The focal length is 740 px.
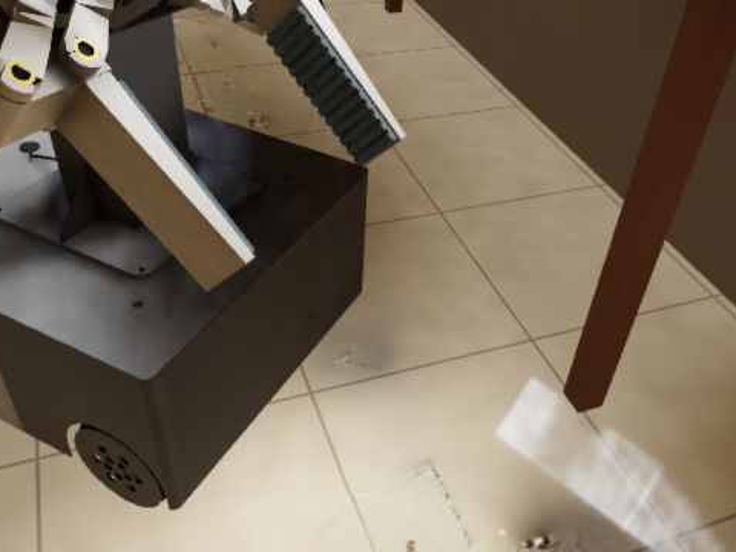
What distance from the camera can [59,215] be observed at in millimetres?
971

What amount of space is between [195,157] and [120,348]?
383mm

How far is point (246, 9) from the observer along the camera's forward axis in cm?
25.8

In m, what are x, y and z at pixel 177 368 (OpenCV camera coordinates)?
(-0.208, 0.101, 0.814)

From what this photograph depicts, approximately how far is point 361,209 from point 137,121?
0.951 metres

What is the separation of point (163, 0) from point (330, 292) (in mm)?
919

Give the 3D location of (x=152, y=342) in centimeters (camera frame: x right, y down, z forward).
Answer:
(-23.6, 7.3, 81.8)

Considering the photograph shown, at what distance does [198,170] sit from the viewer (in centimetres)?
106.8

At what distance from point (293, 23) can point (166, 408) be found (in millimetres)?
650

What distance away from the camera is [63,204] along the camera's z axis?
990 mm

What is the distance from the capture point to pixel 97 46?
0.179m

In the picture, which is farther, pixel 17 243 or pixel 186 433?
pixel 17 243

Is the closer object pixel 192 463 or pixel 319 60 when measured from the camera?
pixel 319 60

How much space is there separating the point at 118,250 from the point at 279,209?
21.9 cm

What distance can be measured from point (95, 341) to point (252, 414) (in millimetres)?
281

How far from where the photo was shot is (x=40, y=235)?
93.8 cm

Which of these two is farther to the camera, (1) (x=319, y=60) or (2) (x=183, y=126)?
(2) (x=183, y=126)

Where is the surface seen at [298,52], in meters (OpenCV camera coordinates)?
(-0.024, -0.075, 0.251)

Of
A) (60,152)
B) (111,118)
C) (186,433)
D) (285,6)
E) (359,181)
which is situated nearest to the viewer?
(111,118)

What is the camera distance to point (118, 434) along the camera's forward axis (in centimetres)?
87.5

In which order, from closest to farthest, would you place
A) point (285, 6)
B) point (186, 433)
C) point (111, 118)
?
1. point (111, 118)
2. point (285, 6)
3. point (186, 433)

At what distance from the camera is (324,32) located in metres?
0.246

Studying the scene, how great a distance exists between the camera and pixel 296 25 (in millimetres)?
247
